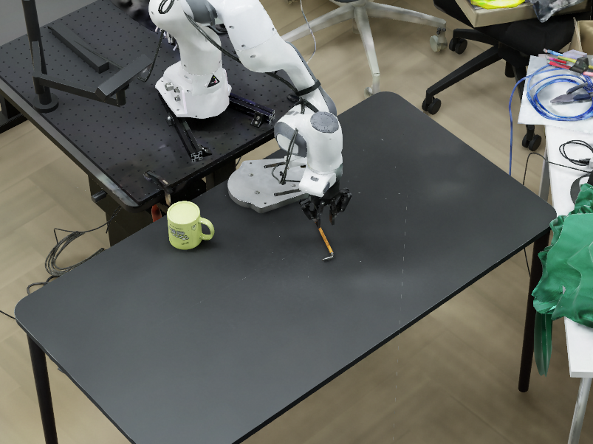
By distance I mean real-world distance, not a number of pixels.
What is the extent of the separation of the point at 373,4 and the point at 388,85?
0.307 meters

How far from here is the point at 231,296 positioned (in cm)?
378.8

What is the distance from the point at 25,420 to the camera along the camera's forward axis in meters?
4.468

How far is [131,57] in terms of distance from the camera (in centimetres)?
440.4

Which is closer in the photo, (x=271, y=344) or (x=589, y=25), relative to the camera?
(x=271, y=344)

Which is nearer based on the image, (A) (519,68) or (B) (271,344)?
(B) (271,344)

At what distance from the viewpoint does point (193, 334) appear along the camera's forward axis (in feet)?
12.148

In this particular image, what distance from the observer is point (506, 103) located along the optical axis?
17.850 ft

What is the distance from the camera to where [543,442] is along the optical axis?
14.401 feet

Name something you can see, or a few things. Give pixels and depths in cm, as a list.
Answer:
- yellow strip (494,4): 495.7 cm
- green mug (186,223): 383.6 cm

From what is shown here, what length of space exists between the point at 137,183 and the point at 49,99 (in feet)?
1.353

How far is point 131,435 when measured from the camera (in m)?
3.491

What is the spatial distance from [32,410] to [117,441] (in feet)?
0.934

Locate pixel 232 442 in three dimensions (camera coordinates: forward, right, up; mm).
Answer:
(3475, -147, -509)

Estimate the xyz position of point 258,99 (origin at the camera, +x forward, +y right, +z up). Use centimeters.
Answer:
(427.0, -10.9, 34.9)

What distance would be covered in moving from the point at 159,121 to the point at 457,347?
118.9cm

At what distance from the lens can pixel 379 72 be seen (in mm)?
5569

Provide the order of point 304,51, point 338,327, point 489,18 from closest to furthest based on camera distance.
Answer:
point 338,327 < point 489,18 < point 304,51
